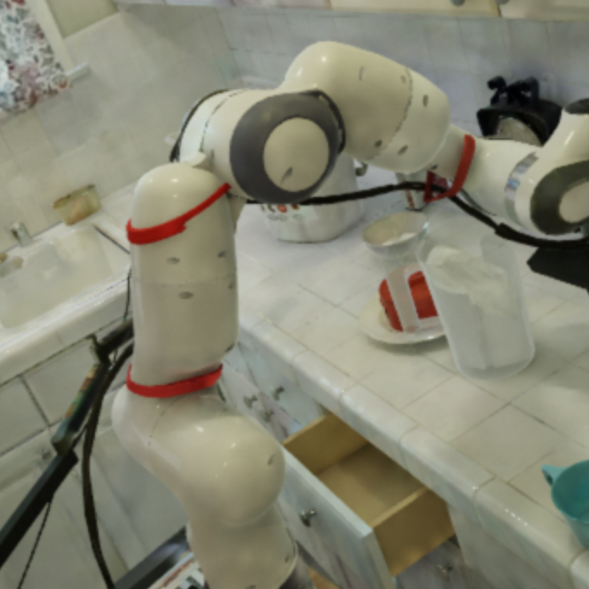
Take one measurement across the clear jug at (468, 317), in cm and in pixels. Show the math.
Real size ≈ 22.8 cm
Edge pixels: (439, 228), (489, 379)
Size in pixels = √((489 − 439)² + (379 − 228)²) = 159 px
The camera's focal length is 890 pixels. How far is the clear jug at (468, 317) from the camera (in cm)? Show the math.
Distance = focal length × real size / size in pixels = 890 × 22.8 / 159 = 127.6 cm
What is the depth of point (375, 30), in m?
1.936
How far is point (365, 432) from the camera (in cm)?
134.7
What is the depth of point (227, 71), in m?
2.685
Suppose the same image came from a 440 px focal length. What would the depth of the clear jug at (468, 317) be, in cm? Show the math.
Distance = focal length × real size / size in pixels = 440 × 22.8 / 159 = 63.1 cm
